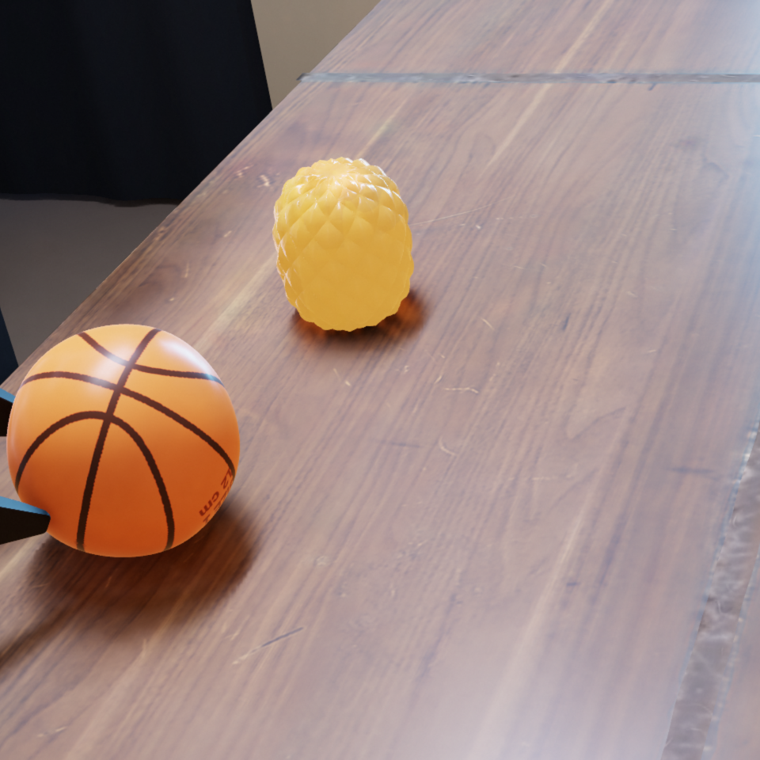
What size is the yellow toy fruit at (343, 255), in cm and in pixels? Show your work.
Real size ≈ 10.5 cm
Edge pixels: (332, 159), (353, 330)
Apparent size = √((353 − 332)² + (330 − 159)²) = 172 px
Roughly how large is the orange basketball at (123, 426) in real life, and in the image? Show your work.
Real size ≈ 11.5 cm
Edge pixels: (123, 324), (123, 557)
Apparent size = 557 − 324 = 233 px
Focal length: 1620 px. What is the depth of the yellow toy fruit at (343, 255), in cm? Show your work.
Depth = focal length × real size ÷ apparent size = 1620 × 10.5 ÷ 172 = 98.9 cm
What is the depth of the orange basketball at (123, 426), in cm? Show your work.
Depth = focal length × real size ÷ apparent size = 1620 × 11.5 ÷ 233 = 80.0 cm
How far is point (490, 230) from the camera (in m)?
1.079
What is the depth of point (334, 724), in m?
0.711
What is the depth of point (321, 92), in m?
1.339
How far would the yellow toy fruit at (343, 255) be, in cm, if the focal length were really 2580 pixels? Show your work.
Depth = focal length × real size ÷ apparent size = 2580 × 10.5 ÷ 172 = 157.5 cm
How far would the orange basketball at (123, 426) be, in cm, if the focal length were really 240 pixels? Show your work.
Depth = focal length × real size ÷ apparent size = 240 × 11.5 ÷ 233 = 11.8 cm
